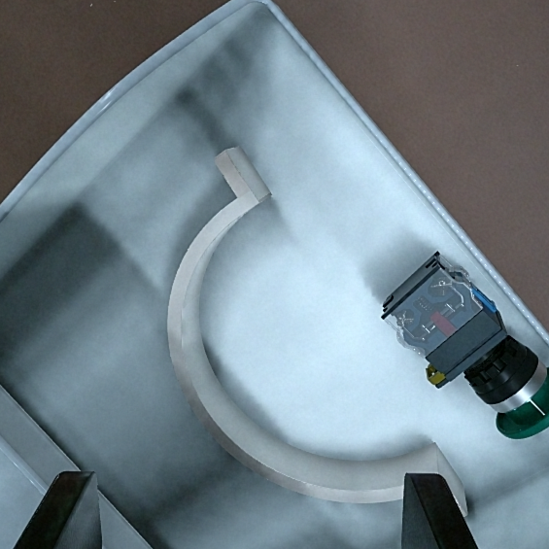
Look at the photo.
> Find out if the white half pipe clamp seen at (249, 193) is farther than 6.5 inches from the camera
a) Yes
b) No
a)
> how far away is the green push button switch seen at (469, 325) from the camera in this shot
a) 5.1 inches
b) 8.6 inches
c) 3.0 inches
b)
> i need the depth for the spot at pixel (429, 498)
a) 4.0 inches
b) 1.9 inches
a)
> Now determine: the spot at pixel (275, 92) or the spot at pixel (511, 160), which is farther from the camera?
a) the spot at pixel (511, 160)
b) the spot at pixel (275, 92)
a)
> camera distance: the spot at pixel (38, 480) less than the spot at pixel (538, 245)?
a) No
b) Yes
b)
